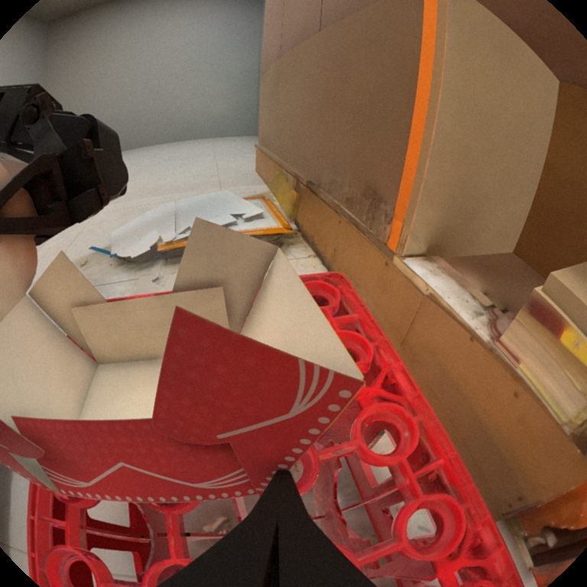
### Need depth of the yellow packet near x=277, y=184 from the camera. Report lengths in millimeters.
999

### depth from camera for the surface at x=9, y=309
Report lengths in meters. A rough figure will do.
0.10

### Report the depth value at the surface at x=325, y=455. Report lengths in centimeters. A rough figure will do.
13

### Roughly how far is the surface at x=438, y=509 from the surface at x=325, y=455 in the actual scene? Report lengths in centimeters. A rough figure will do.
8

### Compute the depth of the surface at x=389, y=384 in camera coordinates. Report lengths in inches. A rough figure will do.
7

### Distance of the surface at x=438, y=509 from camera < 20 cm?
Yes.

